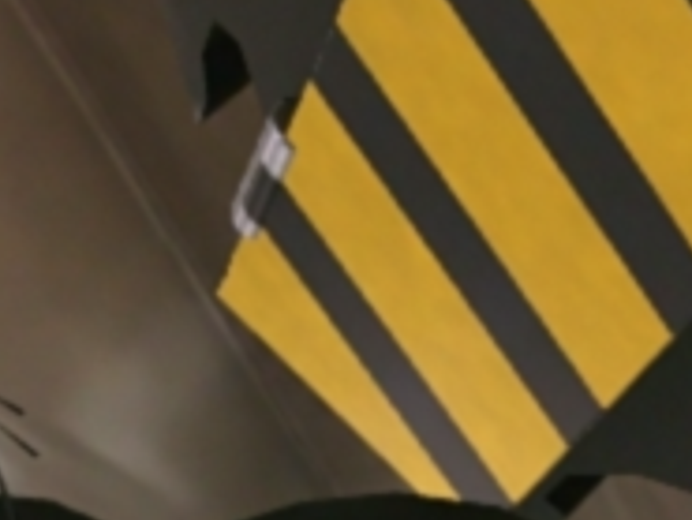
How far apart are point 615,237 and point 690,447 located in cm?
3.4

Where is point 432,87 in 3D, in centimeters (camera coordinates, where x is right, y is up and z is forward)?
(0.6, 1.2, 15.8)

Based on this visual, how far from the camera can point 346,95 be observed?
0.167m

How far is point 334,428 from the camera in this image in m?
0.519

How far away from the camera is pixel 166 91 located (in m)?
0.471

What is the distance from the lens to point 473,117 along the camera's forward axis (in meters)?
0.157

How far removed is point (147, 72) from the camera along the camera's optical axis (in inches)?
18.56

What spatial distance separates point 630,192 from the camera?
148 millimetres

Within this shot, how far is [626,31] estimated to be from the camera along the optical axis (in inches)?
5.43

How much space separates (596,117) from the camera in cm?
14.6

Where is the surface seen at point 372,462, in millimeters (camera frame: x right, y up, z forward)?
(6, -48, 516)

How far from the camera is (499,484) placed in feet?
0.624

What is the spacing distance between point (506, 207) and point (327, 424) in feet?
1.191

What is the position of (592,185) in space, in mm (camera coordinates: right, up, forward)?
(17, 5, 151)
